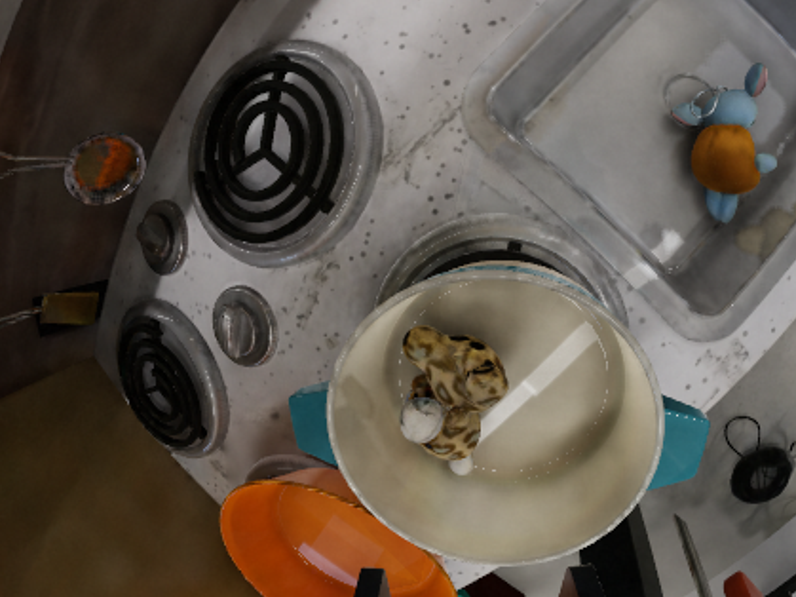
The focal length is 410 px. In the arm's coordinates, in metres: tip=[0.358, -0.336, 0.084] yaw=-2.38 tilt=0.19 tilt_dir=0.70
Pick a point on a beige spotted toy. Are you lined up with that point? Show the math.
Beige spotted toy: pixel (434, 413)
Spot straight below the gripper: (505, 423)
Offset right in the picture ≈ -0.028 m
Offset up in the picture ≈ 0.020 m
Picture right, in the arm's axes = (cos(yaw), sin(yaw)) = (cos(-2.38), sin(-2.38)) = (-0.724, -0.690)
Picture up, in the arm's axes = (-sin(yaw), cos(yaw)) = (0.690, -0.724)
Move = offset right * picture right + offset up * picture up = -0.028 * (-0.724, -0.690) + 0.020 * (0.690, -0.724) = (0.034, 0.005) m
Goal = tip + move = (0.358, -0.336) + (0.034, 0.005) = (0.392, -0.331) m
Length of the move = sqrt(0.034^2 + 0.005^2) = 0.034 m
Lined up (within 0.02 m)? 0.034 >= 0.02, so no
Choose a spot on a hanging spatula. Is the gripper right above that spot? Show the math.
Hanging spatula: pixel (82, 305)
Spot straight below the gripper: (505, 423)
Offset right in the picture ≈ -0.250 m
Offset up in the picture ≈ 0.064 m
Picture right, in the arm's axes = (cos(yaw), sin(yaw)) = (cos(-2.38), sin(-2.38)) = (-0.724, -0.690)
Picture up, in the arm's axes = (-sin(yaw), cos(yaw)) = (0.690, -0.724)
Move = offset right * picture right + offset up * picture up = -0.250 * (-0.724, -0.690) + 0.064 * (0.690, -0.724) = (0.225, 0.126) m
Goal = tip + move = (0.358, -0.336) + (0.225, 0.126) = (0.583, -0.210) m
Length of the move = sqrt(0.225^2 + 0.126^2) = 0.258 m
Lined up (within 0.02 m)? 0.258 >= 0.02, so no
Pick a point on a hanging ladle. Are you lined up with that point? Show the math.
Hanging ladle: pixel (101, 160)
Spot straight below the gripper: (505, 423)
Offset right in the picture ≈ -0.196 m
Offset up in the picture ≈ 0.142 m
Picture right, in the arm's axes = (cos(yaw), sin(yaw)) = (cos(-2.38), sin(-2.38)) = (-0.724, -0.690)
Picture up, in the arm's axes = (-sin(yaw), cos(yaw)) = (0.690, -0.724)
Move = offset right * picture right + offset up * picture up = -0.196 * (-0.724, -0.690) + 0.142 * (0.690, -0.724) = (0.240, 0.032) m
Goal = tip + move = (0.358, -0.336) + (0.240, 0.032) = (0.598, -0.304) m
Length of the move = sqrt(0.240^2 + 0.032^2) = 0.242 m
Lined up (within 0.02 m)? 0.242 >= 0.02, so no
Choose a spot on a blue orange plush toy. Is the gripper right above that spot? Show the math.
Blue orange plush toy: pixel (715, 145)
Spot straight below the gripper: (505, 423)
Offset right in the picture ≈ 0.115 m
Offset up in the picture ≈ 0.148 m
Picture right, in the arm's axes = (cos(yaw), sin(yaw)) = (cos(-2.38), sin(-2.38)) = (-0.724, -0.690)
Picture up, in the arm's axes = (-sin(yaw), cos(yaw)) = (0.690, -0.724)
Move = offset right * picture right + offset up * picture up = 0.115 * (-0.724, -0.690) + 0.148 * (0.690, -0.724) = (0.019, -0.187) m
Goal = tip + move = (0.358, -0.336) + (0.019, -0.187) = (0.377, -0.523) m
Length of the move = sqrt(0.019^2 + (-0.187)^2) = 0.188 m
Lined up (within 0.02 m)? 0.188 >= 0.02, so no
